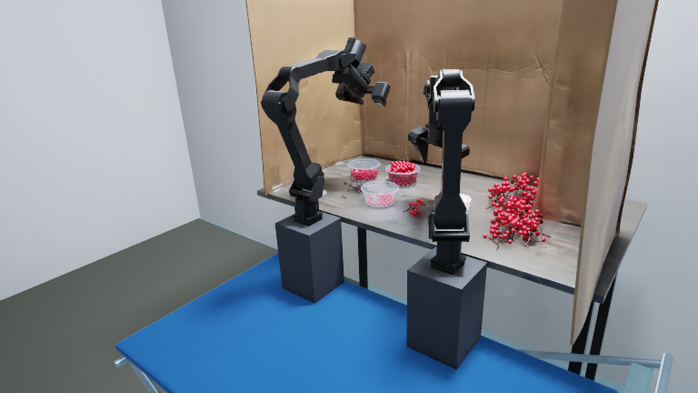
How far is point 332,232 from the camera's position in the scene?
1.359 metres

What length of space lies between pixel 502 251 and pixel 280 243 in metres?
0.634

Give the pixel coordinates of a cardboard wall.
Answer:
(596, 191)

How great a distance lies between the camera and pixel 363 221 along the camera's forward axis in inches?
52.81

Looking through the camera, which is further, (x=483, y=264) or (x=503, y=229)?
(x=503, y=229)

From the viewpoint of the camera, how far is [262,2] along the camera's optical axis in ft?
4.471

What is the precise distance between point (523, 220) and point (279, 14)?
3.132ft

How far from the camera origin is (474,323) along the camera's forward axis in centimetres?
113.1

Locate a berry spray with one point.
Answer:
(513,221)

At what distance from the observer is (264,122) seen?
1.476 metres

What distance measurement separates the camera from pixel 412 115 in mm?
1742

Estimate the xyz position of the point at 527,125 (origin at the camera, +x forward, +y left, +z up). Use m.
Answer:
(1.498, -0.586, 0.234)

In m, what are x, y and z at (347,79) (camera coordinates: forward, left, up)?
(1.357, 0.004, 0.347)

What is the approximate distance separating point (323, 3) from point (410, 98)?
0.462m

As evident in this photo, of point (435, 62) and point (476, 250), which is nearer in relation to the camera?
point (476, 250)

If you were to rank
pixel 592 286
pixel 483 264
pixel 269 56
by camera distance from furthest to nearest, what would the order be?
pixel 269 56 → pixel 483 264 → pixel 592 286

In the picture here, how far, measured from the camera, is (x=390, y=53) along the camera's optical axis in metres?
1.698

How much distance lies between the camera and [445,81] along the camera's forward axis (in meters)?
1.015

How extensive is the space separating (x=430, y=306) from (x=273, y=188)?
0.743 meters
